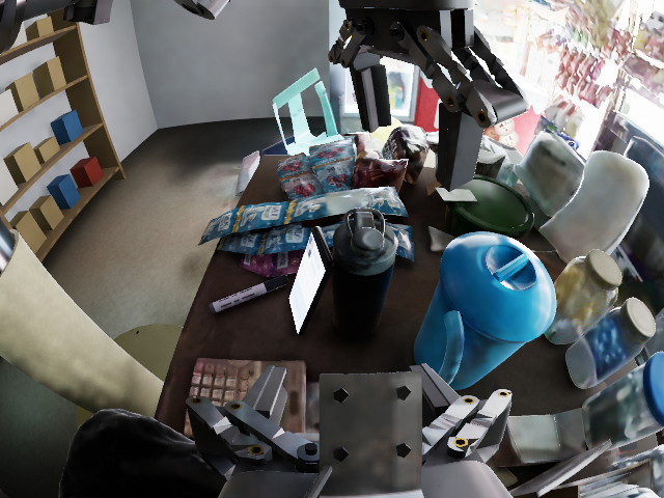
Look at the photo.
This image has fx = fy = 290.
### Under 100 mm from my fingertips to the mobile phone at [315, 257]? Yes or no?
no

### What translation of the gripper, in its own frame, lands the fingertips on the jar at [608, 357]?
right: 381 mm / down: 68 mm / forward: 71 mm

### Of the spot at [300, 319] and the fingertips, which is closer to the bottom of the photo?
the fingertips

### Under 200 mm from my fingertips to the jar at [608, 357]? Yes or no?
no

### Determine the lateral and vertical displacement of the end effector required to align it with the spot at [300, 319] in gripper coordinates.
left: 55 mm / down: 16 mm

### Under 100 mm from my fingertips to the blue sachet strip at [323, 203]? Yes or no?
no

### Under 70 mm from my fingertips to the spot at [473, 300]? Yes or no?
no

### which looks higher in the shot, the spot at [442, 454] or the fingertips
the fingertips

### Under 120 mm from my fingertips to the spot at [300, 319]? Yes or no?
no

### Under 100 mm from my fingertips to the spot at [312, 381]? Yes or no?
no

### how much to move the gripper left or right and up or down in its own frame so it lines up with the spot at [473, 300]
right: 115 mm / up: 40 mm

